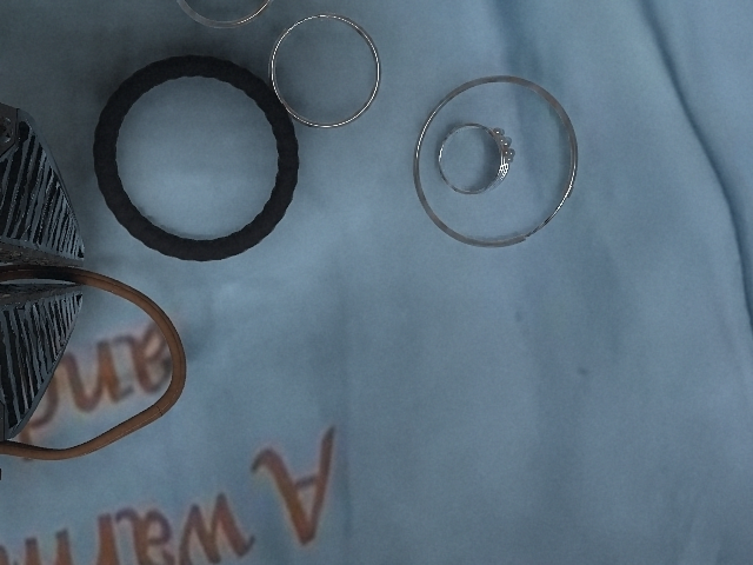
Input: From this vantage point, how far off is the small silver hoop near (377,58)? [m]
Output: 0.215 m
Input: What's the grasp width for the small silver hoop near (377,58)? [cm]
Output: 3.0 cm
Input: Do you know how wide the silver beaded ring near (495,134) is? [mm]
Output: 20 mm
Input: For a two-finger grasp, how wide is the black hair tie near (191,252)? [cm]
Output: 5.4 cm
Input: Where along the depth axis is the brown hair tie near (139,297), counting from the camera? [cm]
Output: 19.3 cm
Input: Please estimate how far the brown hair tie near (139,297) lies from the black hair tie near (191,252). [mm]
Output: 28 mm
